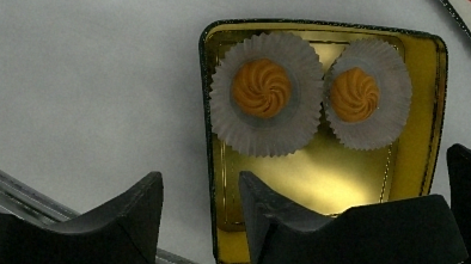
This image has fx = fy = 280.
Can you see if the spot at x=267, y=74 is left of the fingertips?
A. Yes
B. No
B
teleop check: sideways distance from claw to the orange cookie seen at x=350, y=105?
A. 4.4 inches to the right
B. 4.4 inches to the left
A
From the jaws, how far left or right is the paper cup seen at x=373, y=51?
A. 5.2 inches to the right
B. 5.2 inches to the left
A
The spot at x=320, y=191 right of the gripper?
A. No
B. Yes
B
